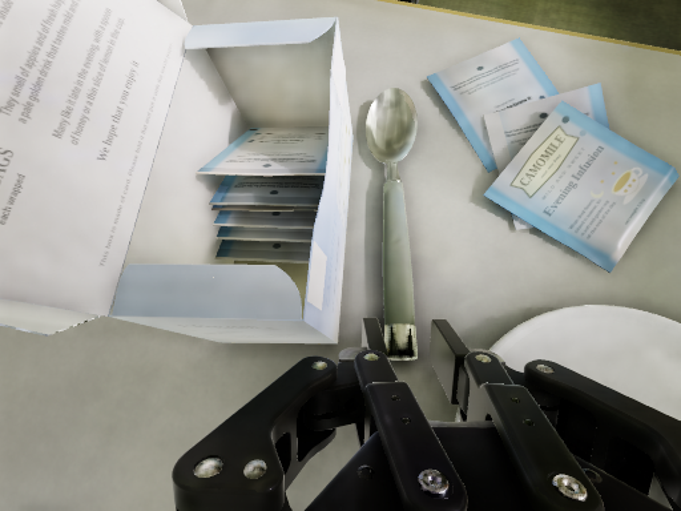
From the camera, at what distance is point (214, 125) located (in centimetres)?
17.8

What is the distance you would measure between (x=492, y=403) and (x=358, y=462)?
4.0 cm

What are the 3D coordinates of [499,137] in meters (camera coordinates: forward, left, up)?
(0.208, -0.095, 0.070)

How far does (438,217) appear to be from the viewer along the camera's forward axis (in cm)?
20.2

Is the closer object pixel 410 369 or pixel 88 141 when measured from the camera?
pixel 88 141

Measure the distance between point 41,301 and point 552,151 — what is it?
237mm

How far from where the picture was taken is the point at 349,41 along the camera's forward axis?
0.822ft

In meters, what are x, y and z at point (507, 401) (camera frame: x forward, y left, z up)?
(0.093, -0.045, -0.039)

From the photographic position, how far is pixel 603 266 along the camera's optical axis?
0.182 metres

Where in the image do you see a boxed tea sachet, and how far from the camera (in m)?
[283, 157], 0.166 m

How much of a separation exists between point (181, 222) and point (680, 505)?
0.576ft

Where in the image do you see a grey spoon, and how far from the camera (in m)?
(391,115), 0.222 m

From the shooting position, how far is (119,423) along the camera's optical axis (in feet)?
0.609

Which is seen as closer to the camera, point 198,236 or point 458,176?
point 198,236

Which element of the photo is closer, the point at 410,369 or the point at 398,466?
the point at 398,466

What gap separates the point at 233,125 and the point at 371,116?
0.086 metres

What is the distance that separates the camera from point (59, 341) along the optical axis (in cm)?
20.4

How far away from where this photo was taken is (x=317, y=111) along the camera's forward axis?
0.660 ft

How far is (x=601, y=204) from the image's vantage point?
0.186 metres
